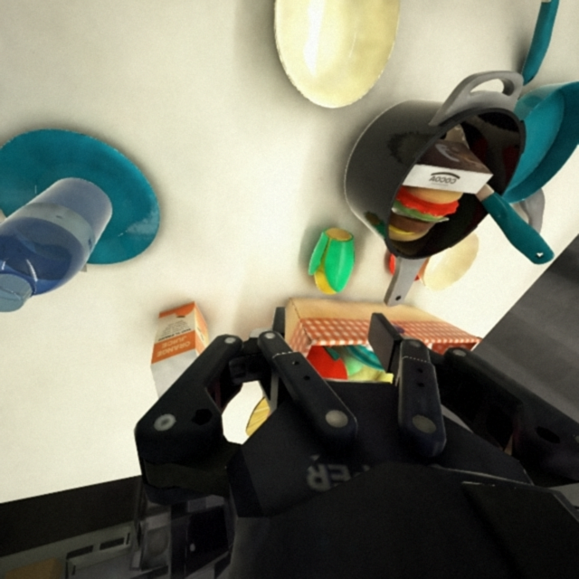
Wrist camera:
* **which farther the spot at 161,221 vs the spot at 171,424:** The spot at 161,221
* **which farther the black pot at 365,184 vs the translucent blue bottle at 60,213:** The black pot
* **which farther the spot at 166,346 vs the spot at 460,460:** The spot at 166,346
* **which farther the spot at 167,429 vs the spot at 479,173:** The spot at 479,173
